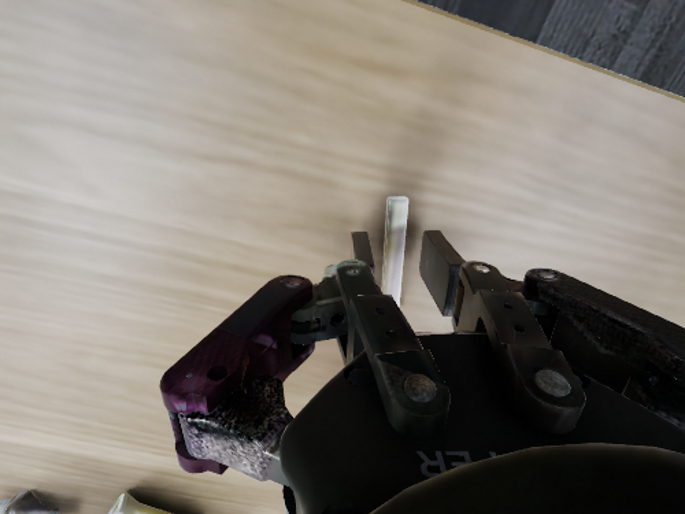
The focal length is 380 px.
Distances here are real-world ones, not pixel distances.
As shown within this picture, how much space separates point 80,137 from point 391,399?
6.41 inches

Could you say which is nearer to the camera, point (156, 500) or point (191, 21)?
point (191, 21)

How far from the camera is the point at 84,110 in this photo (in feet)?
0.500

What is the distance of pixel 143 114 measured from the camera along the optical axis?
0.154 m

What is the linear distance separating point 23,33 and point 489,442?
19.8cm

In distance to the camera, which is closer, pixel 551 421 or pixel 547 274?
pixel 551 421

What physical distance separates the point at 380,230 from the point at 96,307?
0.148 meters

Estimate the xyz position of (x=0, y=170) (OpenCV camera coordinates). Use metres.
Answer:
(-0.146, -0.036, 0.160)

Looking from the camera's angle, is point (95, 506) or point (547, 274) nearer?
point (547, 274)

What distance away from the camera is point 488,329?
9.8 centimetres

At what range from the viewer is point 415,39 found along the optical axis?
0.149 meters

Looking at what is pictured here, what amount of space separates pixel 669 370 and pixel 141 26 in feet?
0.633

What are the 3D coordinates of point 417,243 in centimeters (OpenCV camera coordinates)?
(3.5, -0.6, 18.4)

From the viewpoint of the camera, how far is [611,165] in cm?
17.3

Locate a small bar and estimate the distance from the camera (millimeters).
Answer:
(399,240), 177 millimeters

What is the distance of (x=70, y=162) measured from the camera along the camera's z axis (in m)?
0.160

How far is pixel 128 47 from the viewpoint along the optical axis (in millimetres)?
144

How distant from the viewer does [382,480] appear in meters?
0.064
